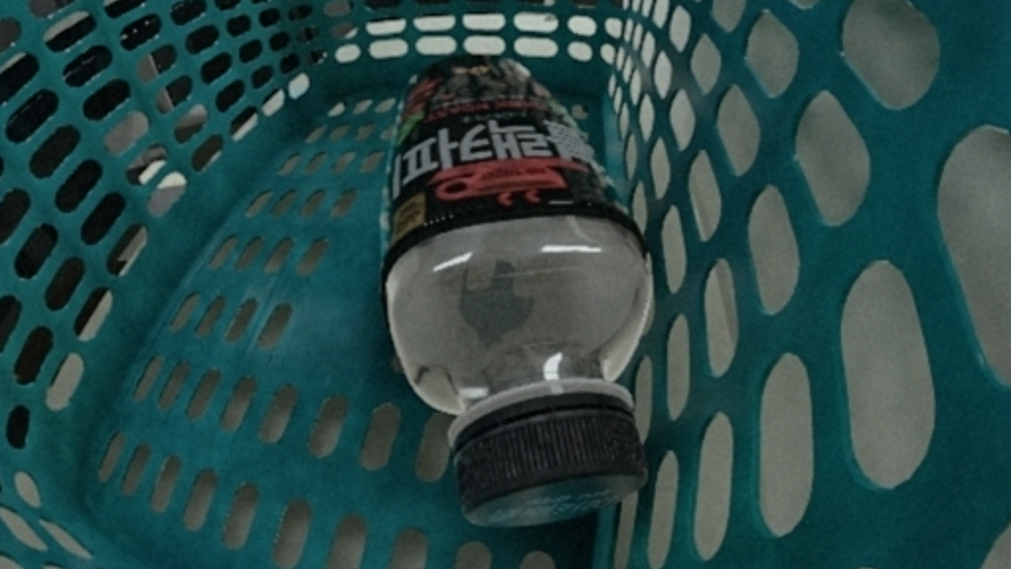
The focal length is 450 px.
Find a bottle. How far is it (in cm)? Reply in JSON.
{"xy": [504, 162], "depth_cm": 10.1}
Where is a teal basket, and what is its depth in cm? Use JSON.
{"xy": [899, 530], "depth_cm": 2.3}
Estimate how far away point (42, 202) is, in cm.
10.8
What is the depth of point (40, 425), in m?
0.110
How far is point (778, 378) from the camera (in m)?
0.117
